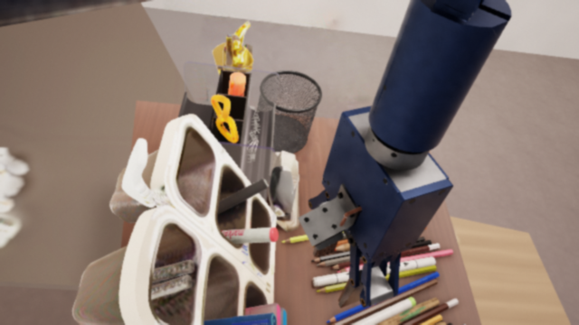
What distance is the blue coloured pencil at 435,274 from the camera at?
Answer:
22.6 inches
Calculate the distance from the surface at 135,277 to the blue coloured pencil at 435,274.
Answer:
15.8 inches
I'd like the distance from the camera to the gold figurine at 232,47.
Answer:
22.5 inches
What's the z-distance of the black mesh cup at 289,145 from the camera?
Answer:
26.4 inches
So how far away from us is the orange scissors at 223,114 in this picture?
Answer:
18.8 inches
please estimate depth for the brown coloured pencil at 393,300
Answer:
21.4 inches
Find out if the surface at 201,191 is farther than 8.7 inches from the camera
Answer yes or no.
Answer:
yes
Compute the depth of the surface at 327,236 in camera coordinates.
Answer:
13.2 inches
